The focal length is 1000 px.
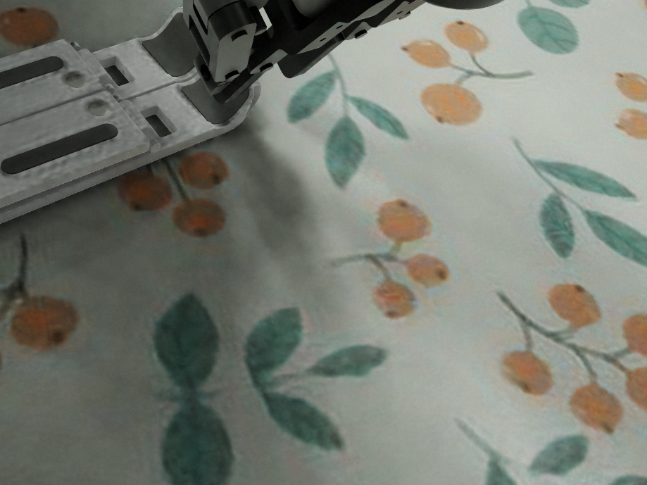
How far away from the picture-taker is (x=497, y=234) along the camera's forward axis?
1.374 ft

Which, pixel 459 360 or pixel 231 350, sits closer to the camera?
pixel 231 350

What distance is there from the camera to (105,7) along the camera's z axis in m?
0.440

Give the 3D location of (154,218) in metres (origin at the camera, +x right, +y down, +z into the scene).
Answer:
(-0.064, -0.009, 0.378)

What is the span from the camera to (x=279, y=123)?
0.425 metres

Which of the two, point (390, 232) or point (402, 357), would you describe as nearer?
point (402, 357)

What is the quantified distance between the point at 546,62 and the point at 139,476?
296 mm

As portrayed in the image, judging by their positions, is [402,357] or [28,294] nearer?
[28,294]

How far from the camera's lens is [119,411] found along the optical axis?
0.328 metres

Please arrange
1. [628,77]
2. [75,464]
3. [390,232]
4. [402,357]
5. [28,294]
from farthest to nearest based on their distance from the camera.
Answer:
[628,77], [390,232], [402,357], [28,294], [75,464]

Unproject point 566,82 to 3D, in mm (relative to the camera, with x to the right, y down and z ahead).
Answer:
(119, -78, 492)

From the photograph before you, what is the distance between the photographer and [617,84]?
50.1 centimetres

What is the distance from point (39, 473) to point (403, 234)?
6.73 inches

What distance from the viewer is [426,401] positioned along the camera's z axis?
36.1 cm

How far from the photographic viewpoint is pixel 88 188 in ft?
1.243

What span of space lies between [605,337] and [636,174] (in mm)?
100

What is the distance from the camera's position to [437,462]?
347mm

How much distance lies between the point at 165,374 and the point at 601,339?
0.571 ft

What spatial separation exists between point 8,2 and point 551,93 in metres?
0.253

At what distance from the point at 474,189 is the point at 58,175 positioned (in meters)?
0.176

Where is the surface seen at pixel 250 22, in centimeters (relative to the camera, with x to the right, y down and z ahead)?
(-2.1, -6.2, 28.4)

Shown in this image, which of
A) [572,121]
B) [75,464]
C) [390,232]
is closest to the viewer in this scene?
[75,464]

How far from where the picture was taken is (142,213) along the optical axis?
0.378 m
